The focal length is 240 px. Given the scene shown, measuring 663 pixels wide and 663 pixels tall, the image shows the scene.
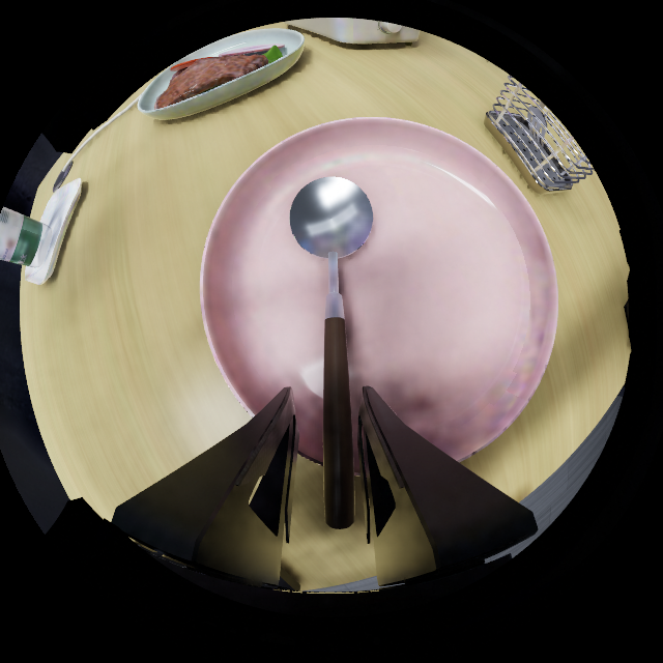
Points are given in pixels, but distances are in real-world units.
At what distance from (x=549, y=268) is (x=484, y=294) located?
52 mm

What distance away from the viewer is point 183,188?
0.144 m

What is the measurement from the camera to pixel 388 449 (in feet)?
0.175

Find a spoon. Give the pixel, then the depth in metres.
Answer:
(333, 202), 0.131 metres

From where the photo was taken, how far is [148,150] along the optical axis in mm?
149

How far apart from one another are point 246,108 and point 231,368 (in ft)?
0.754

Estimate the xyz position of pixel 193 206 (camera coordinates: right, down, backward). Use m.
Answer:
(-0.102, -0.092, -0.142)

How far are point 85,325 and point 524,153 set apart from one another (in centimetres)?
43.8

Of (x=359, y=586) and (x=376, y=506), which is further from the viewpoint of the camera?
(x=359, y=586)

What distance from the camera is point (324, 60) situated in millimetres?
149

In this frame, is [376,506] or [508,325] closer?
[376,506]

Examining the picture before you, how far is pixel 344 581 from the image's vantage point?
0.414 ft

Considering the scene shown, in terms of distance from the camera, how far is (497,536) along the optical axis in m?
0.022

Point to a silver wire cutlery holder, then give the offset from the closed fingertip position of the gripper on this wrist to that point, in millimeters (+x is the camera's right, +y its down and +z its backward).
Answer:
(508, 132), offset (172, -221, -31)

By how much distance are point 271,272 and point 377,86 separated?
21.7cm

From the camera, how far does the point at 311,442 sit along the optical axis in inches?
4.43

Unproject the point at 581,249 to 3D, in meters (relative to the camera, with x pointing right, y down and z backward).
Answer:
(0.240, -0.079, -0.133)

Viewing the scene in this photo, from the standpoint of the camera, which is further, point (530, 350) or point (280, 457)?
point (530, 350)

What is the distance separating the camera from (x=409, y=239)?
0.436ft
